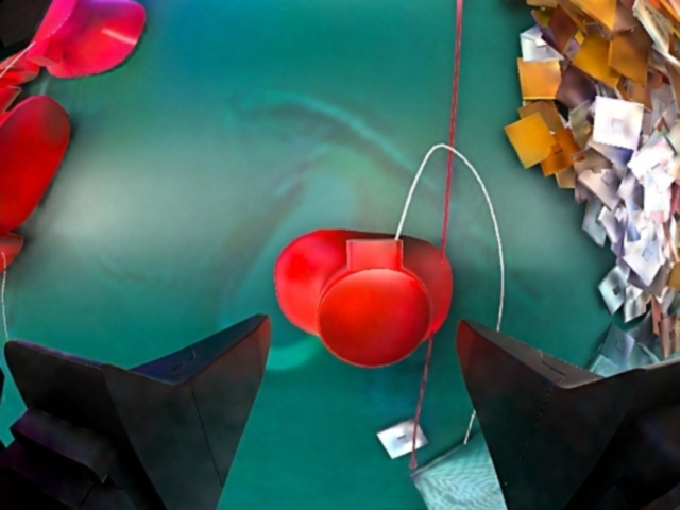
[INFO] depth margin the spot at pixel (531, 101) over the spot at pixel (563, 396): 9.0 cm
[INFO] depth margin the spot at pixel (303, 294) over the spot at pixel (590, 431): 9.9 cm
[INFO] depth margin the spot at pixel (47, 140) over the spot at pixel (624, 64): 4.2 cm
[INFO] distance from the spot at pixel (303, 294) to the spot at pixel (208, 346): 6.9 cm
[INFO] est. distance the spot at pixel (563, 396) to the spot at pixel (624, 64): 13.2 cm
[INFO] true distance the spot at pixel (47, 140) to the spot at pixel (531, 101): 26.1 cm
